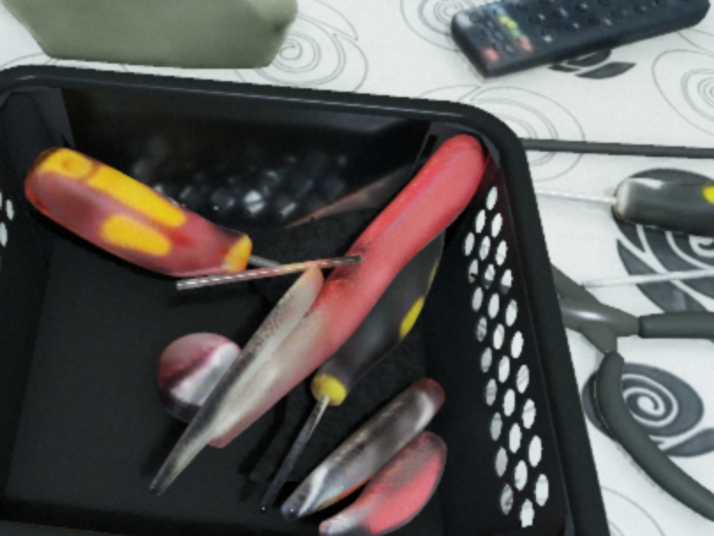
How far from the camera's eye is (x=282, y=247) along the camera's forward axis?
1.307 ft

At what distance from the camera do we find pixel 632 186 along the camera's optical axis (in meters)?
0.441

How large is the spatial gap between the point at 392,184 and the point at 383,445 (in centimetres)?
10.6

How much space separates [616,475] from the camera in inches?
14.77

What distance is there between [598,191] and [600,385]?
10.7 centimetres

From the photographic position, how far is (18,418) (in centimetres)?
35.0

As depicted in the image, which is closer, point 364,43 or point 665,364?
point 665,364

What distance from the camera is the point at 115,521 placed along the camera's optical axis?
1.094ft

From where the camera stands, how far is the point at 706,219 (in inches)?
17.20

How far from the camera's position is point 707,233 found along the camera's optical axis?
17.38 inches

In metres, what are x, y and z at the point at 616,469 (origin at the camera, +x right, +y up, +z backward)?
(0.088, -0.069, -0.377)

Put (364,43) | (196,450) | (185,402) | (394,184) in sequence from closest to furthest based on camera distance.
1. (196,450)
2. (185,402)
3. (394,184)
4. (364,43)

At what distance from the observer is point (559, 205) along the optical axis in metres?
0.455

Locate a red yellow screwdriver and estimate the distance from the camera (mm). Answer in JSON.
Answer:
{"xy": [106, 223], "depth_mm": 359}

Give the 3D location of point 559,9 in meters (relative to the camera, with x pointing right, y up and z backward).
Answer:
(0.095, 0.122, -0.512)

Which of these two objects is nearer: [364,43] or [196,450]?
[196,450]

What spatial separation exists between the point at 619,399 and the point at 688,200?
9.9 cm

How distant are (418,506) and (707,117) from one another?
0.891ft

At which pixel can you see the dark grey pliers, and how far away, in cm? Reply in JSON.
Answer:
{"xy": [690, 492], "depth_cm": 36.4}

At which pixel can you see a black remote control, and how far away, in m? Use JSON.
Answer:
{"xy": [582, 4], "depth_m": 0.517}
